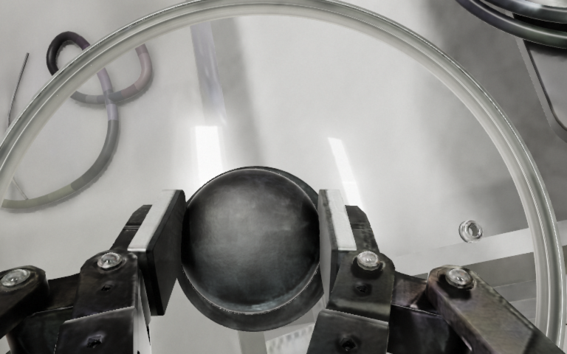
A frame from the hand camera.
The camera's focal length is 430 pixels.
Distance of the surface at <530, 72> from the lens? The camera is 22.6 cm from the surface at <530, 72>.
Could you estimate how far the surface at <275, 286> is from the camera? It's 12.9 cm away.
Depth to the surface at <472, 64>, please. Somewhere near 44.7 cm.
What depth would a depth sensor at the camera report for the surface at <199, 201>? The camera is 13.7 cm from the surface at <199, 201>.
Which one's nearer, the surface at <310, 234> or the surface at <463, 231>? Closer: the surface at <310, 234>
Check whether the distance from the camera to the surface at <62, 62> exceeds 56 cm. No.
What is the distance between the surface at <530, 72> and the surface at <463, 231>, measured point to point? Around 11.3 cm, point to point.
